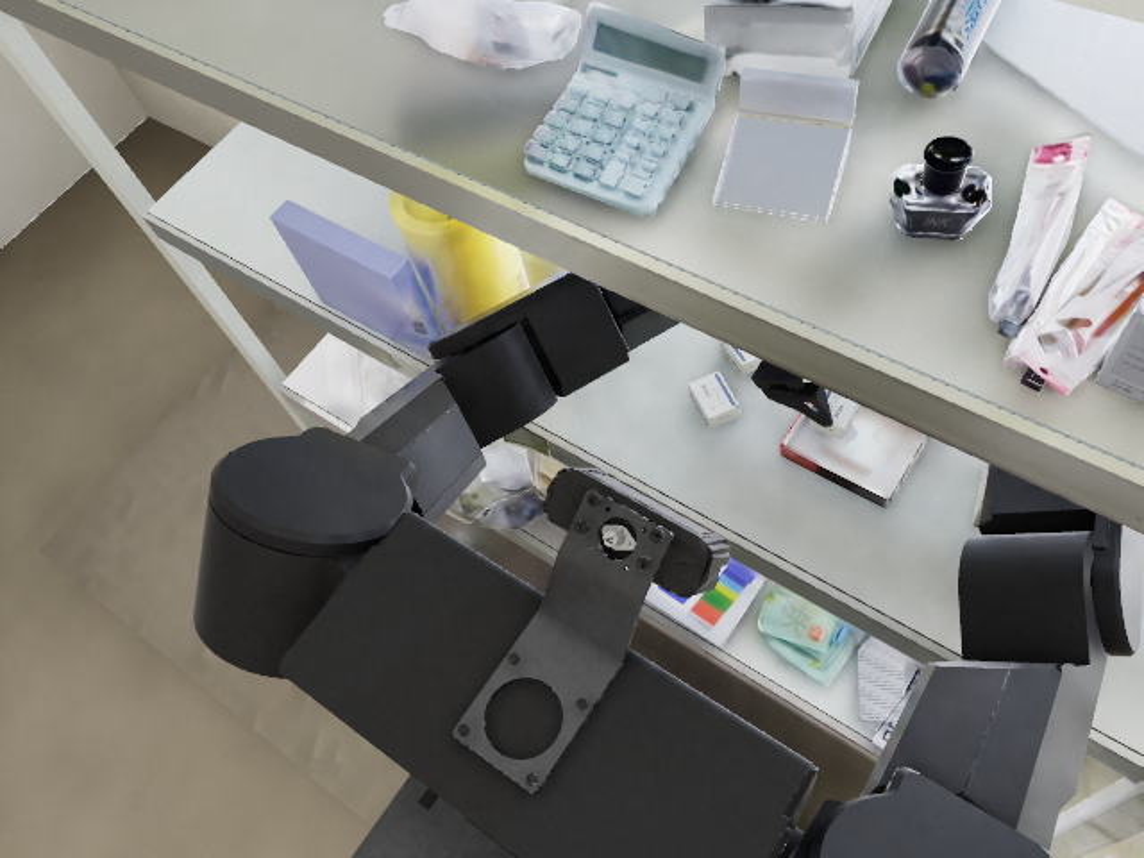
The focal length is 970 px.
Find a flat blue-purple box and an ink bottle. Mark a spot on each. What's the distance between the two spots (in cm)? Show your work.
Flat blue-purple box: at (342, 254), depth ≈ 111.2 cm
Ink bottle: at (976, 199), depth ≈ 64.1 cm
Gap in the image plane ≈ 53.2 cm
Depth gap = 111.2 - 64.1 = 47.1 cm
Straight-line distance = √(gap in the image plane² + depth gap²) = √(53.2² + 47.1²) = 71.1 cm
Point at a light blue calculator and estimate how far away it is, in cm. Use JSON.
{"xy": [631, 117], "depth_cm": 75.7}
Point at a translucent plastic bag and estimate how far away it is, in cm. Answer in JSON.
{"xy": [547, 24], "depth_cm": 77.8}
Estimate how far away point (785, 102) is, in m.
0.709
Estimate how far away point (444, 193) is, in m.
0.807
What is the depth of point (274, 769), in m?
1.918
